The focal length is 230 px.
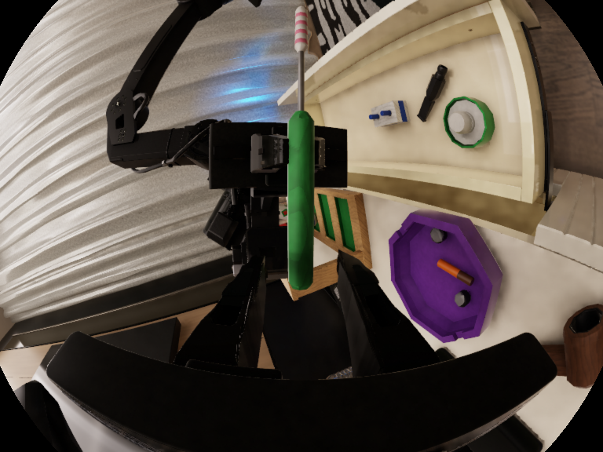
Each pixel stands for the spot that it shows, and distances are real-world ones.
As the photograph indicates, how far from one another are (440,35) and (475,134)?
12.6 cm

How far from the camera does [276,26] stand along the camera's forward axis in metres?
0.95

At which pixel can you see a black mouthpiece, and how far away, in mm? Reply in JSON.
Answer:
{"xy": [431, 94], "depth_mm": 243}

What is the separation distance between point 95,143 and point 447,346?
1.50 meters

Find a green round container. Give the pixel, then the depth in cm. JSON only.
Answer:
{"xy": [479, 103], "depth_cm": 18.0}

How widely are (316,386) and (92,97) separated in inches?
57.76

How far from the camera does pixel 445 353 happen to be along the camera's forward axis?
215 millimetres

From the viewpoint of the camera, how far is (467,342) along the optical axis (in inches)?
7.42

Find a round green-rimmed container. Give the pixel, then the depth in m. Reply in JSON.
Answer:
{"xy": [460, 116], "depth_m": 0.194}

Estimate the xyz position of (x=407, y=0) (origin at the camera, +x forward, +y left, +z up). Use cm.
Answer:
(12.3, -10.0, 21.3)

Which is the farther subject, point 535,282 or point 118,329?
point 118,329

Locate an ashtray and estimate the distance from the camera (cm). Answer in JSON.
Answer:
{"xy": [415, 284], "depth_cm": 25.6}

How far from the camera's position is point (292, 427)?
22 mm

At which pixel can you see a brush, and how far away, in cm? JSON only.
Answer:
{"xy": [296, 204], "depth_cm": 10.4}

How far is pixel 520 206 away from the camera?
0.693 ft

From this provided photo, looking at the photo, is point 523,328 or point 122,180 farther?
point 122,180

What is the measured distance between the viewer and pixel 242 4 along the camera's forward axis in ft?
2.52

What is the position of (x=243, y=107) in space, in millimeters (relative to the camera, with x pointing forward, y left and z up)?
(992, 286, 581)

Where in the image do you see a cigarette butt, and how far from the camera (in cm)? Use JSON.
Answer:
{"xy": [444, 265], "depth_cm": 19.4}

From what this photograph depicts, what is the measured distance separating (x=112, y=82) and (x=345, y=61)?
1205mm

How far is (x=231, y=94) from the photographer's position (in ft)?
3.29

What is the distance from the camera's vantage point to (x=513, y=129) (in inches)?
6.54

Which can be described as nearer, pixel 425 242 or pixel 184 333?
pixel 425 242
